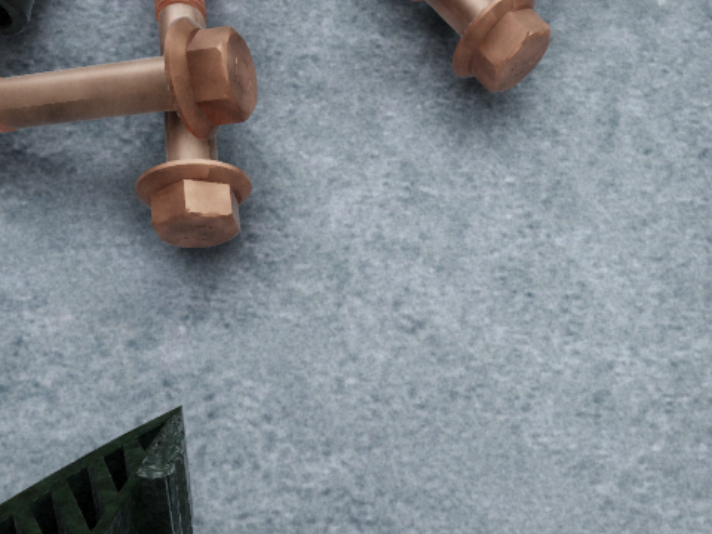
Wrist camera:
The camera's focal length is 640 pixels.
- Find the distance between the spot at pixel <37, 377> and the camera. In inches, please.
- 4.7 in
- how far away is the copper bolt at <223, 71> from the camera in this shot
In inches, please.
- 4.1 in
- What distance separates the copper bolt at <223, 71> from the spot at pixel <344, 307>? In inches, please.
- 1.8 in
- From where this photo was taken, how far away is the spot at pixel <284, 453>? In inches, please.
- 4.5 in
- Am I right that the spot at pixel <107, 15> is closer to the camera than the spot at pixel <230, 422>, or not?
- no
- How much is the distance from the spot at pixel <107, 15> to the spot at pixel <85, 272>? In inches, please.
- 2.2 in
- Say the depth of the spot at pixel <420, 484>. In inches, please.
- 4.4 in
